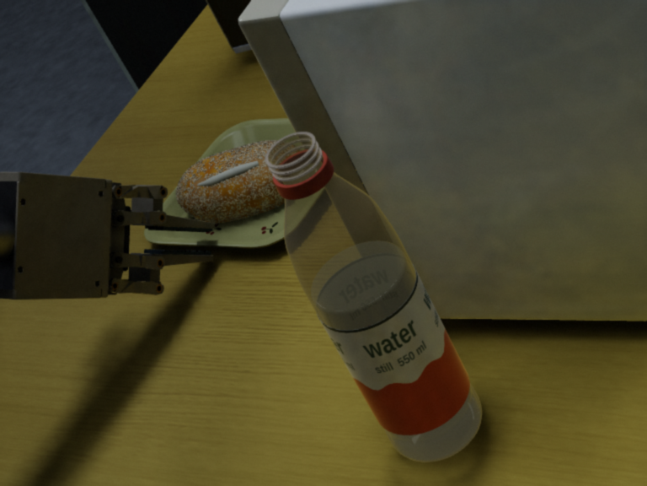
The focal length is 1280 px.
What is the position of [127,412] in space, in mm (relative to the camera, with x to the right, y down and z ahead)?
(-137, 118, 893)

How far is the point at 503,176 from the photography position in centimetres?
69.6

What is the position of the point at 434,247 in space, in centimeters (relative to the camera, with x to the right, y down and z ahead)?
(6.6, 0.3, 76.0)

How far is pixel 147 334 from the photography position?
95.3 cm

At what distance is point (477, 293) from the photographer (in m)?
0.774

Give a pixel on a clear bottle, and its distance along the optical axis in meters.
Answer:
(398, 310), 0.670 meters

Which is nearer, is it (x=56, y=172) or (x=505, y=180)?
(x=505, y=180)

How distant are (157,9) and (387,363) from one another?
1.824 meters

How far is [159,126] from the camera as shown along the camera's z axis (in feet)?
3.915

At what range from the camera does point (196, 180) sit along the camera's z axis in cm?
100.5

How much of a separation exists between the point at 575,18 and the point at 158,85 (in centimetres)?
71.5

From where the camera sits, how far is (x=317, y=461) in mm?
781

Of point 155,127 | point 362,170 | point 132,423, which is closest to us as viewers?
point 362,170

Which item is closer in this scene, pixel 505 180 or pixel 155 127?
pixel 505 180

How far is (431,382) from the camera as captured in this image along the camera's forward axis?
700 millimetres

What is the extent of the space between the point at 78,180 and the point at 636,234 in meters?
0.371

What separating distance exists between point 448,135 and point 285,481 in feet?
0.785

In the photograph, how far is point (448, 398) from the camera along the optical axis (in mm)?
712
